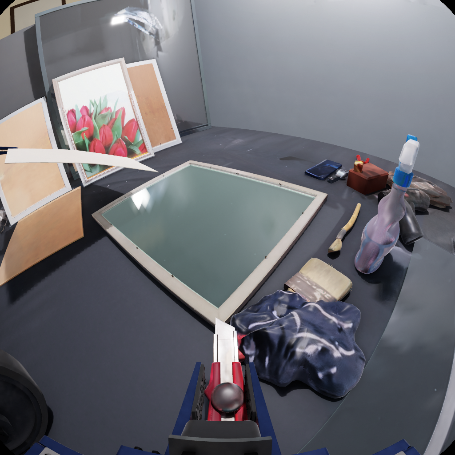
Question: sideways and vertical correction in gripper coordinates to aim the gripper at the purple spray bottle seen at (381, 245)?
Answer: 22.3 centimeters to the right / 8.9 centimeters up

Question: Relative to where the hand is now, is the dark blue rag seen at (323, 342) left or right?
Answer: Right

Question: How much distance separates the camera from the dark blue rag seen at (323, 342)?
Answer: About 18.5 centimeters

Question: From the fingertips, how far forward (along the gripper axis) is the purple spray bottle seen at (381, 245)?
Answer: About 11.7 centimeters

